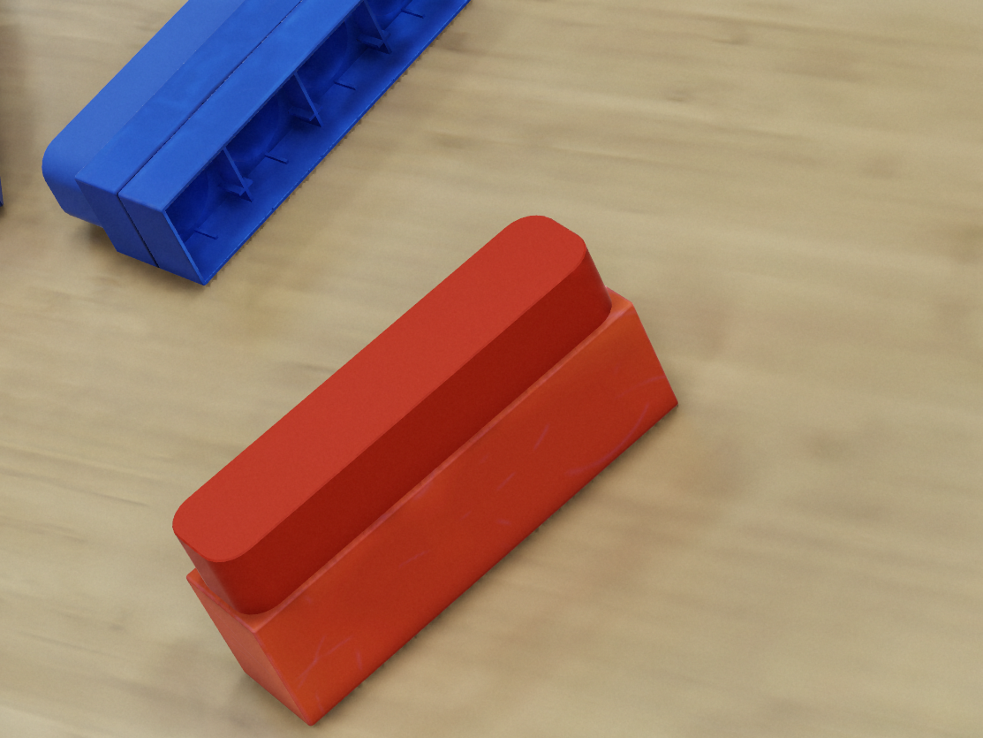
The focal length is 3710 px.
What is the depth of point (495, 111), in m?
1.050
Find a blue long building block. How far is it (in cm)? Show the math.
Position in the image: (209, 178)
Edge pixels: (240, 64), (332, 149)
Apparent size = sqrt((332 - 240)^2 + (149 - 64)^2) = 125 px
True size: about 3.6 cm
Distance = focal length * true size / apparent size = 3710 * 3.6 / 125 = 106.8 cm
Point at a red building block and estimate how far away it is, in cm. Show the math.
Position in the image: (339, 537)
Edge pixels: (221, 636), (620, 294)
Apparent size = sqrt((620 - 221)^2 + (636 - 294)^2) = 526 px
True size: about 12.9 cm
Distance = focal length * true size / apparent size = 3710 * 12.9 / 526 = 91.0 cm
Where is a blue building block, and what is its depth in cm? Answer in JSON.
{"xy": [119, 147], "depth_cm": 104.8}
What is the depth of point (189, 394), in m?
1.015
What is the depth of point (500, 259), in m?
0.916
